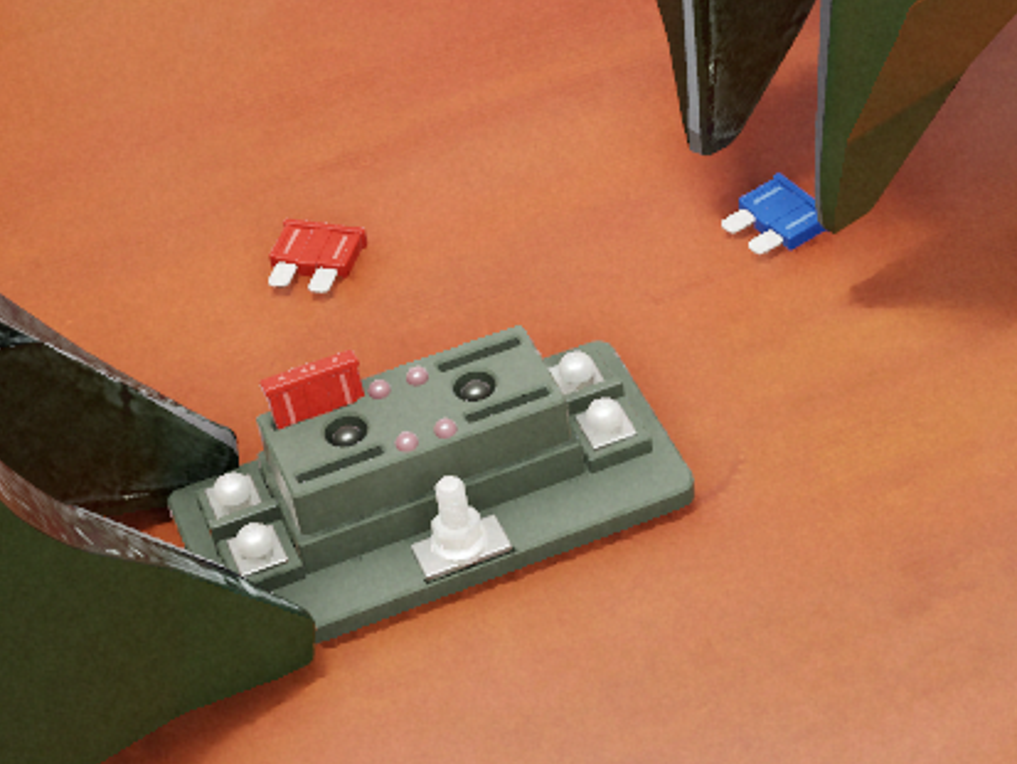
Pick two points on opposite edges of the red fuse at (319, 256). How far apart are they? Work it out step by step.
Real size: about 1.9 cm
Edges: (271, 251), (354, 261)
Size in the image = sqrt((354 - 271)^2 + (261 - 251)^2) = 84 px
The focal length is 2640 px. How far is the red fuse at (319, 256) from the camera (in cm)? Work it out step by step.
Distance = focal length * real size / size in the image = 2640 * 1.9 / 84 = 59.7 cm
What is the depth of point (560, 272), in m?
0.586
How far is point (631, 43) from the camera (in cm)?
64.5
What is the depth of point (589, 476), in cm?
53.2
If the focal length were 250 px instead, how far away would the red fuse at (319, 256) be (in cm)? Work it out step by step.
Distance = focal length * real size / size in the image = 250 * 1.9 / 84 = 5.7 cm
